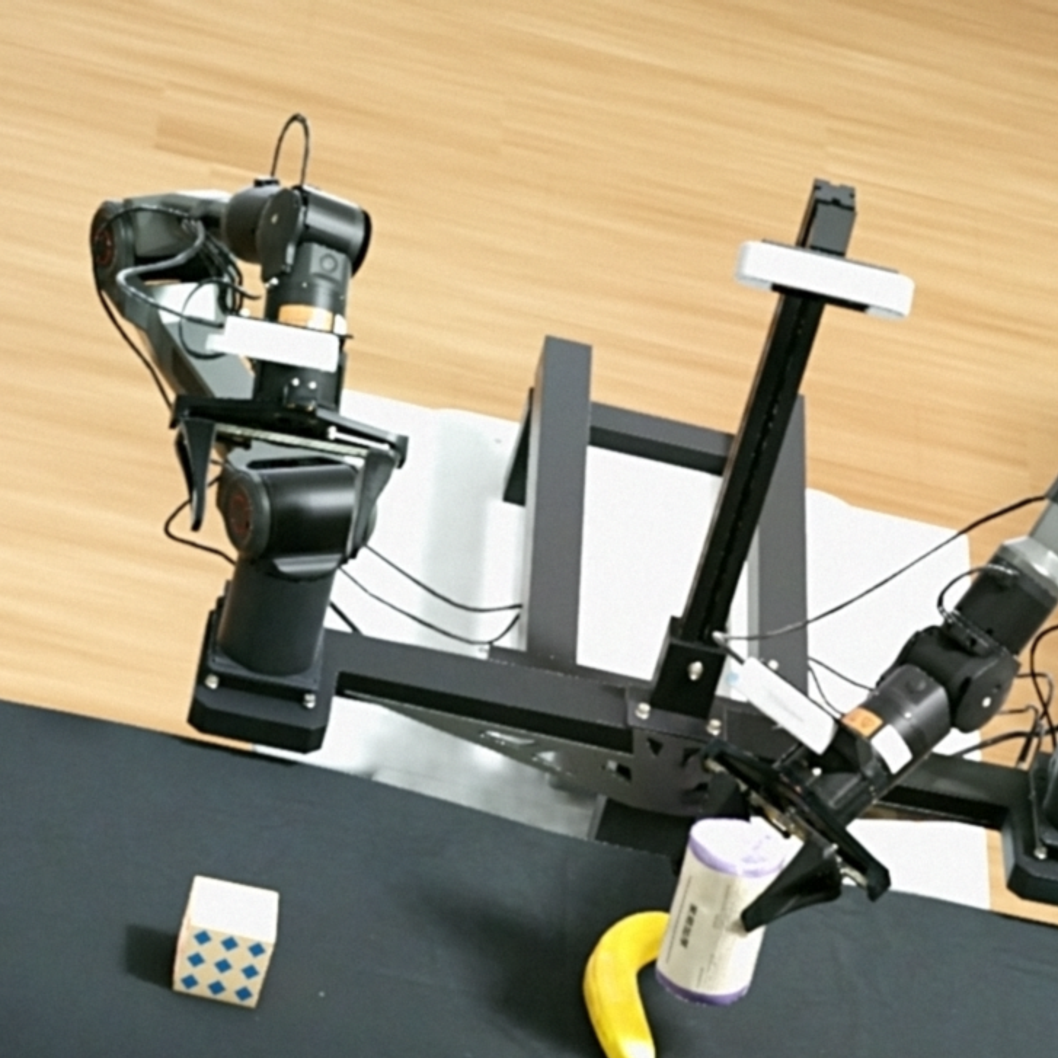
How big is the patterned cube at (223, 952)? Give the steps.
Real size ≈ 7.7 cm
Endpoints: (213, 998), (238, 886)
Size in pixels = √((238 − 213)² + (998 − 886)²) = 115 px
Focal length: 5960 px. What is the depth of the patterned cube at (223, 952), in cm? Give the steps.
Distance from the camera = focal length × real size ÷ size in pixels = 5960 × 7.7 ÷ 115 = 399.1 cm
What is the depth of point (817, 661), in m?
4.545
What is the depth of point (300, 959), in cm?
404.2
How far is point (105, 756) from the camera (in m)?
4.188
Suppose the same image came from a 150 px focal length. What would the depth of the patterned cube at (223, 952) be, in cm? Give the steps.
Distance from the camera = focal length × real size ÷ size in pixels = 150 × 7.7 ÷ 115 = 10.0 cm
